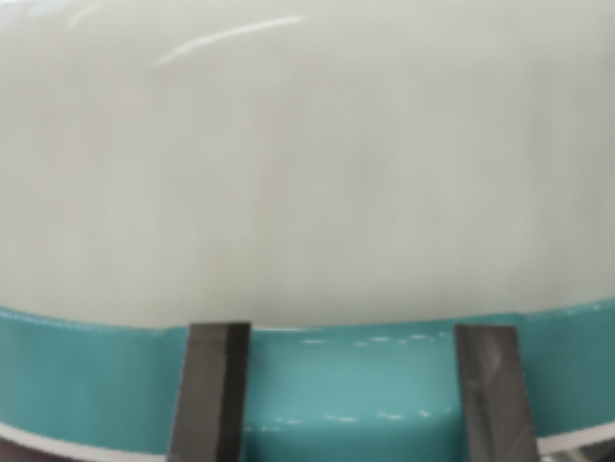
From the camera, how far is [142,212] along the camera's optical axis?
170 millimetres

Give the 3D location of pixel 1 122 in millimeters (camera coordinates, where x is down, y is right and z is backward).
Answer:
(-14, -39, -181)

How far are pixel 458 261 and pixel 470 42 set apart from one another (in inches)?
1.01

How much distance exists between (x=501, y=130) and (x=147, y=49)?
4.3 centimetres

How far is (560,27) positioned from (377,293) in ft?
0.125

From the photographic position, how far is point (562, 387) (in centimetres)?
17.1

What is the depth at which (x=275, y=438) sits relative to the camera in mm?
148

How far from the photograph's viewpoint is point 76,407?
0.177 m

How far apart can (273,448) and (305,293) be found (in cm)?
2.4

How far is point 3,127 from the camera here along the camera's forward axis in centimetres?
18.1

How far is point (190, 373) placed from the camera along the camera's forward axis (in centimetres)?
15.3

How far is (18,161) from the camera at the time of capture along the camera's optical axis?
180mm

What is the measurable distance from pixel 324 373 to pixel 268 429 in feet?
0.040

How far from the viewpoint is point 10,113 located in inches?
7.06

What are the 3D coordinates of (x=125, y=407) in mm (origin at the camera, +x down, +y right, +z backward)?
(21, -22, -173)

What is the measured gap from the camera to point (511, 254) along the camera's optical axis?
0.169 m

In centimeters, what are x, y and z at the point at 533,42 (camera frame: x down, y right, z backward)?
(-2.2, 2.7, -16.5)
